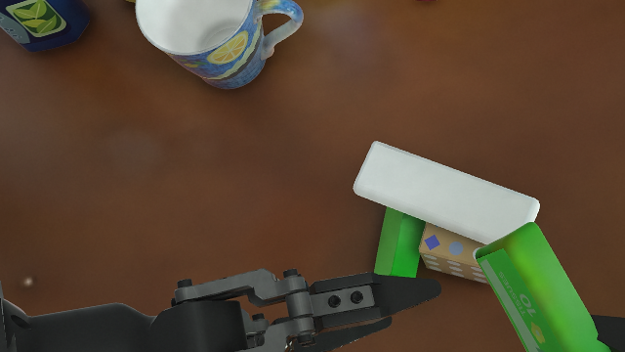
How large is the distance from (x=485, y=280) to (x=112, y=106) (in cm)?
35.7

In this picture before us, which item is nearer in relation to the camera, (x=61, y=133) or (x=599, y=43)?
(x=599, y=43)

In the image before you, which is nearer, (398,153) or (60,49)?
(398,153)

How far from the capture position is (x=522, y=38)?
84.5 cm

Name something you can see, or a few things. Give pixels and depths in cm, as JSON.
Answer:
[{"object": "white rectangular block", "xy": [428, 178], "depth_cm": 75.4}, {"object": "green tissue pack", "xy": [538, 310], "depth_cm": 49.0}]

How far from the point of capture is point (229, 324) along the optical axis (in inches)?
17.35

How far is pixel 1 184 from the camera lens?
2.967 ft

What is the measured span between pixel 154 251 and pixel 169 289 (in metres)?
0.035

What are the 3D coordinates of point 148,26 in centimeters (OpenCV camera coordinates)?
(-12.8, -11.6, 81.5)

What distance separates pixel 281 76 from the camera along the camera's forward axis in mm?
880

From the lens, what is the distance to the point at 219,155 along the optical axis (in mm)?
869

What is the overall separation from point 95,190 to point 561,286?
0.498 metres

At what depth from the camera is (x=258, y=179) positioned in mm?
855

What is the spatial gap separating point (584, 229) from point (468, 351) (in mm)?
127

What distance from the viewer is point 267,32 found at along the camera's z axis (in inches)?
35.29

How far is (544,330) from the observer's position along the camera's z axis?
493mm

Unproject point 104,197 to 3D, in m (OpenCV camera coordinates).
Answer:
(-0.176, 0.018, 0.880)

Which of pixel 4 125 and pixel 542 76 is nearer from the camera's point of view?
pixel 542 76
